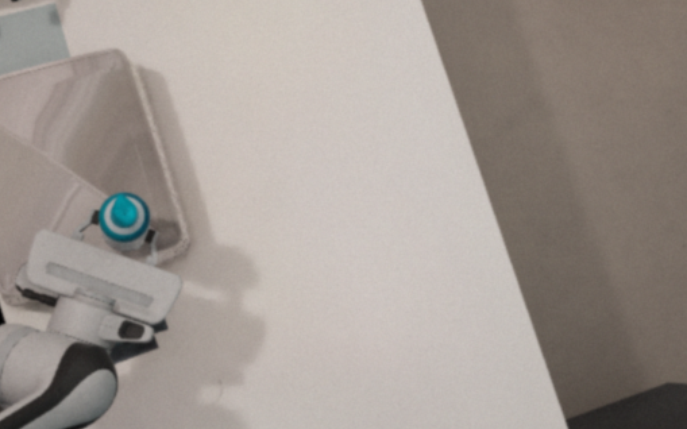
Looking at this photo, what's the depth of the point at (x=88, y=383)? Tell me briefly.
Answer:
Depth: 4.1 ft.
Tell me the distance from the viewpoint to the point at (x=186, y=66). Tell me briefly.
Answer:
Depth: 5.7 ft.
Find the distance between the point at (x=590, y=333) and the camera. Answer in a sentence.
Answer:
The camera is 8.6 ft from the point at (x=590, y=333).
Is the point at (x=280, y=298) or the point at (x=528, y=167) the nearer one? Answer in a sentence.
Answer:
The point at (x=280, y=298) is closer to the camera.
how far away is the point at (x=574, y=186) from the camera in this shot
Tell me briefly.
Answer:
Somewhere near 8.8 ft.
